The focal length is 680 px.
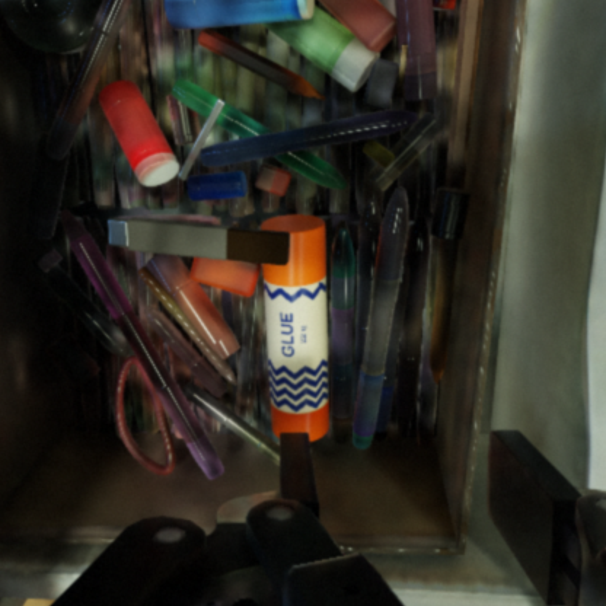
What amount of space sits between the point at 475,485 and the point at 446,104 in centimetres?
17.3

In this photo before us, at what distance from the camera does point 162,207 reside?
0.985 ft

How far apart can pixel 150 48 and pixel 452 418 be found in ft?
0.642

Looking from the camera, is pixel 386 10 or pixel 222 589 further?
pixel 386 10

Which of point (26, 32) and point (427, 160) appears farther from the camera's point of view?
point (427, 160)

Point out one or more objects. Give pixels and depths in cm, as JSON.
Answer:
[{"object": "dark purple pen", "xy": [162, 385], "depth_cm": 27.7}, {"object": "navy pen", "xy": [337, 134], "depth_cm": 23.6}, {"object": "green glue stick", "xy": [337, 45], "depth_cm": 23.6}, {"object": "purple marker", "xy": [424, 77], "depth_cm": 23.5}, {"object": "grey flash drive", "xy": [165, 241], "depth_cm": 26.1}, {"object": "blue glue stick", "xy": [268, 2], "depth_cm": 22.3}]

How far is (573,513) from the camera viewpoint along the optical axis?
0.128 metres

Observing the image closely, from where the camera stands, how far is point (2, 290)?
280 millimetres

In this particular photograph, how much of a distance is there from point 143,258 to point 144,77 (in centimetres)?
7.5

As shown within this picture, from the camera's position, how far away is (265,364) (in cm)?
31.4

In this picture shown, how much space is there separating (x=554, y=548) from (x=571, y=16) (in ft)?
0.617

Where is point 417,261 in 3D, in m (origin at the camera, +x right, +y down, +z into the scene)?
(0.044, -0.016, 0.260)

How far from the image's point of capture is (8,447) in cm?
29.1

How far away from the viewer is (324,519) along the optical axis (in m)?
0.280

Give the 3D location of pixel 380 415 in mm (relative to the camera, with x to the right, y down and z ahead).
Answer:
(34, 50, 299)

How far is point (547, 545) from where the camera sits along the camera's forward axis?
0.430 feet

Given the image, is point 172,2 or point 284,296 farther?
point 284,296

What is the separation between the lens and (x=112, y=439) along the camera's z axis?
335 mm
